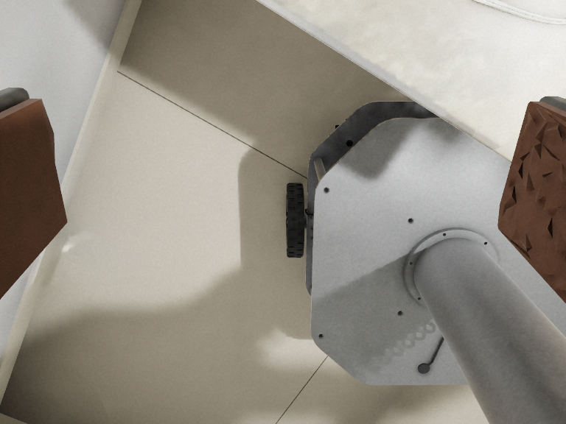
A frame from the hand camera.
how far forward along the gripper's axis is the white cable near [561, 21] relative to the finger tips
Tell me briefly.
=> 12.0 inches along the approach axis.
move needed by the fingertips to reach the point at [565, 0], gripper frame
Reply in plain English.
=> To get to the point at [565, 0]: 8.7 inches to the right, 0.7 inches up and 12.1 inches forward.
The point at [387, 67] closer than 8 inches to the fingertips?
=> no
What distance is the point at [491, 137] from the robot's fingertips? Tell me briefly.
=> I'd put it at 14.2 inches.
Determine if the white cable near [561, 21] is positioned left of the end effector.
=> no
